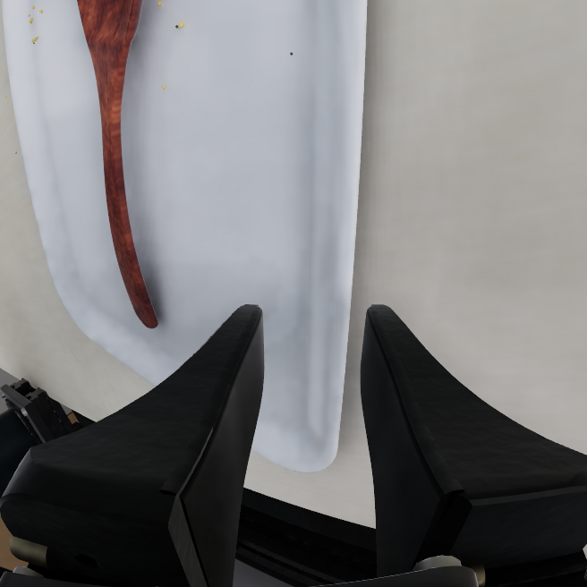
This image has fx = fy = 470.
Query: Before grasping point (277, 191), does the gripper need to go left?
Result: Yes
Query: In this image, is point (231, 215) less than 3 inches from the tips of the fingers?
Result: Yes
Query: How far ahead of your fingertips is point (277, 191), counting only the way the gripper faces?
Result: 3.6 centimeters
